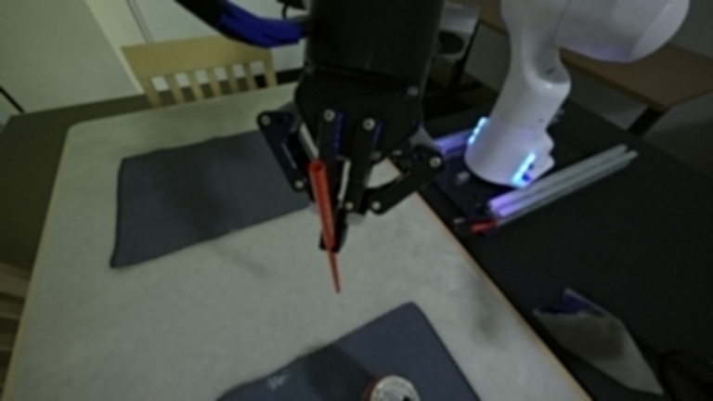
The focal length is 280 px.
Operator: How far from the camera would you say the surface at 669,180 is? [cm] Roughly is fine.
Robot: 78 cm
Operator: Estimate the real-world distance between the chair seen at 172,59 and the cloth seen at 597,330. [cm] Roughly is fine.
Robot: 124 cm
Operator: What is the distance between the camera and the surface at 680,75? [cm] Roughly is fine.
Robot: 122 cm
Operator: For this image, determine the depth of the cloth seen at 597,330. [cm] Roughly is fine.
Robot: 47 cm
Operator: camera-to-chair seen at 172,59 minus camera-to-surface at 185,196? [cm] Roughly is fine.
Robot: 24 cm
